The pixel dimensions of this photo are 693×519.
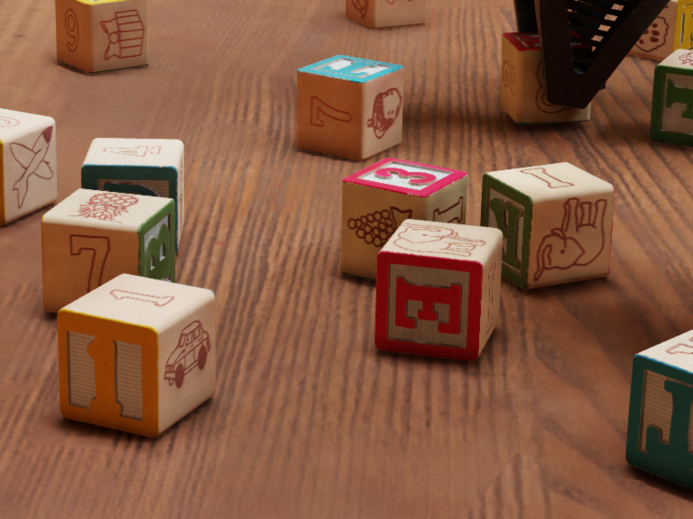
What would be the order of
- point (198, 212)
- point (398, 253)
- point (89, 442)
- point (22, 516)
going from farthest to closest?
point (198, 212) → point (398, 253) → point (89, 442) → point (22, 516)

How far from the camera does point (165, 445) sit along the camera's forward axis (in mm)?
500

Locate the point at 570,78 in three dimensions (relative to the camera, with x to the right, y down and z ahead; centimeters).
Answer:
(8.6, -7.0, 77.0)

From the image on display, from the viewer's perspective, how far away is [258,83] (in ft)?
2.756

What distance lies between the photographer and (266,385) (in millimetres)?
537

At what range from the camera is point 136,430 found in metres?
0.504

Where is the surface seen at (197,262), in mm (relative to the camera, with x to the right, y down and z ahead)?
(-47, 1, 628)

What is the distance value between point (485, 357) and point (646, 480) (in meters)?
0.084

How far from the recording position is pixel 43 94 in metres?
0.816

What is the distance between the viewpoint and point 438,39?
0.924 metres

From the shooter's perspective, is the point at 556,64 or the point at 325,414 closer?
the point at 325,414

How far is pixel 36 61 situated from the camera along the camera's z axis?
0.866 m

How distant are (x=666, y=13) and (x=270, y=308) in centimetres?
35.6

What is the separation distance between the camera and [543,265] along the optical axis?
60.9 centimetres

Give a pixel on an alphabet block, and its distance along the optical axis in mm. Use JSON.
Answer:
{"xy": [520, 48], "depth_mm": 772}

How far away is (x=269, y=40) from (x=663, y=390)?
46.4 cm

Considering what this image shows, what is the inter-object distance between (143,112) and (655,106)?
201 millimetres

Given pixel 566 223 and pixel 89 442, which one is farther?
pixel 566 223
